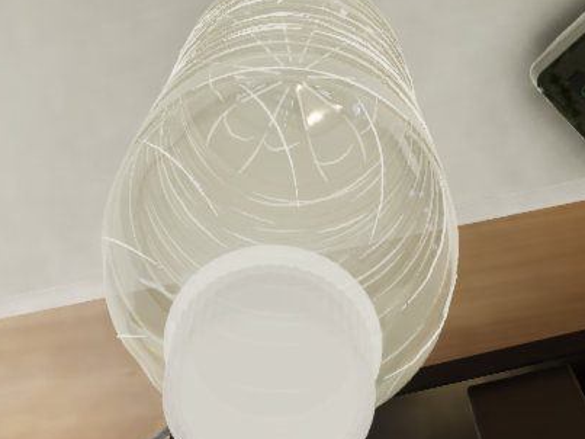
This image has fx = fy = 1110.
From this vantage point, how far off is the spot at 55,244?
34.9 cm
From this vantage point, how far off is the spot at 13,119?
33.5 cm
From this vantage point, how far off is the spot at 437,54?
32.6 cm
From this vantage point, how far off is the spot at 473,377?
94.3 cm
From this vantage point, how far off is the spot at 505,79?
32.8 cm
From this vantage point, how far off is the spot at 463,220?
35.0 cm
